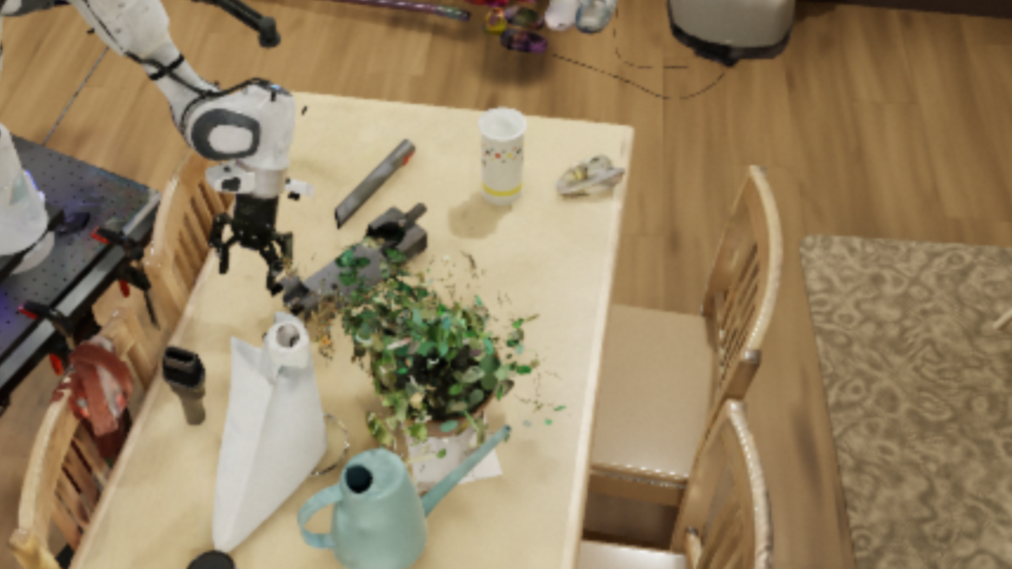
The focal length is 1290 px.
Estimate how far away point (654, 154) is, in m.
3.635
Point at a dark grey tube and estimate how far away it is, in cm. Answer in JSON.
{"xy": [388, 168], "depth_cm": 254.7}
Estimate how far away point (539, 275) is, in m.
2.347
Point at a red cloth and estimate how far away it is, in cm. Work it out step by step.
Position in the image: (93, 374)
Edges: (75, 417), (129, 368)
Size in pixels = √((129 − 75)² + (417 − 368)²) = 73 px
Physical size ≈ 11.5 cm
Distance = focal length × physical size ÷ size in pixels = 1290 × 11.5 ÷ 73 = 203.2 cm
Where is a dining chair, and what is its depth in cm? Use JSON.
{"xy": [50, 435], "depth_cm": 201.8}
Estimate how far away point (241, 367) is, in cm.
190.7
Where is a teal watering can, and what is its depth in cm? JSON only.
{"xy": [380, 537], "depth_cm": 186.6}
